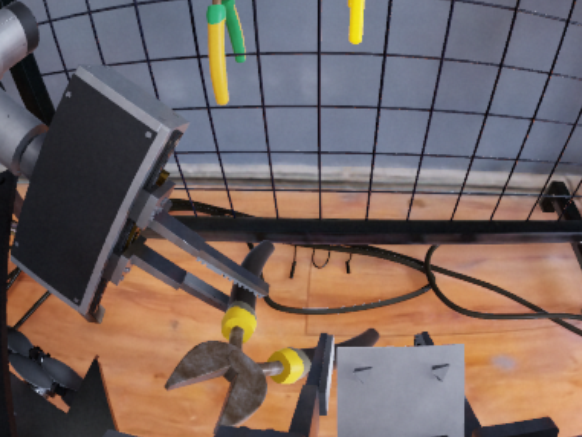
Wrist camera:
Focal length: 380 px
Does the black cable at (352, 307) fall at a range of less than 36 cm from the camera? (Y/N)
N

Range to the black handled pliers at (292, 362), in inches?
8.8

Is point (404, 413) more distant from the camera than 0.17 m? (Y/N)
N

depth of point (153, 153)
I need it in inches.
8.6

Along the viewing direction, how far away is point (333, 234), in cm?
56.8

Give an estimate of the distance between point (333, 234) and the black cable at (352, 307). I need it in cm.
12.0

